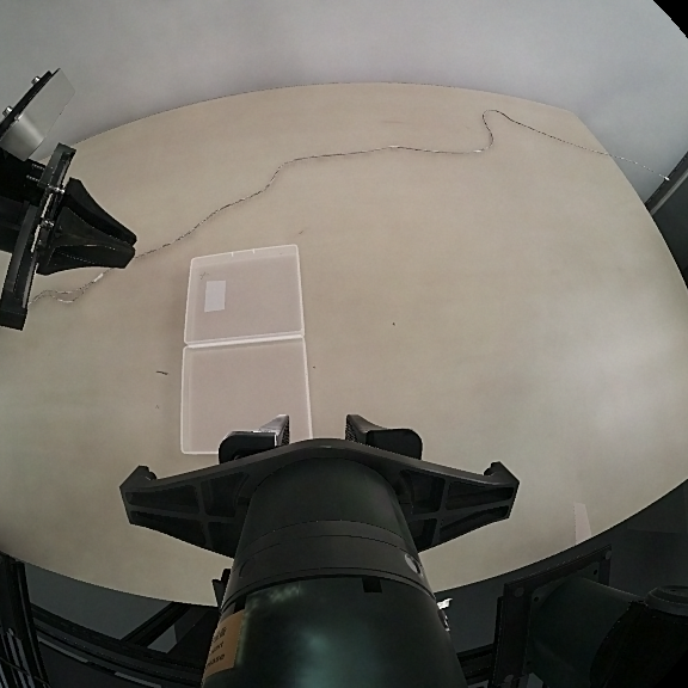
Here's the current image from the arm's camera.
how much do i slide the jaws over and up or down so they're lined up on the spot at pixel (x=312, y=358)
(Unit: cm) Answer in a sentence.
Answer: It needs 0.2 centimeters left and 2.9 centimeters up.
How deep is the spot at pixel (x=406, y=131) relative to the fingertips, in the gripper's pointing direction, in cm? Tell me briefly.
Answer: 23.6 centimeters ahead.
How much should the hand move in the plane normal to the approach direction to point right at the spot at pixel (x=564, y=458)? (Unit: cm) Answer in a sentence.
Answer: It's 23.3 centimeters right and 5.6 centimeters down in the gripper's frame.
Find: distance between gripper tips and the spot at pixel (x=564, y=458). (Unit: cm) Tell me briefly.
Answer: About 24.0 centimeters.
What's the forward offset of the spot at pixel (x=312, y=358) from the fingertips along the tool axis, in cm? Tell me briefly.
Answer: Close to 8.8 centimeters.
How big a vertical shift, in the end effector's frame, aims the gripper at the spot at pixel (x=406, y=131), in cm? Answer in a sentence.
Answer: Move 31.8 centimeters up.
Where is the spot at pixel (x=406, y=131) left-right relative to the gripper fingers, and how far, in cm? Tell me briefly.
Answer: For the spot at pixel (x=406, y=131): 13.2 centimeters right.
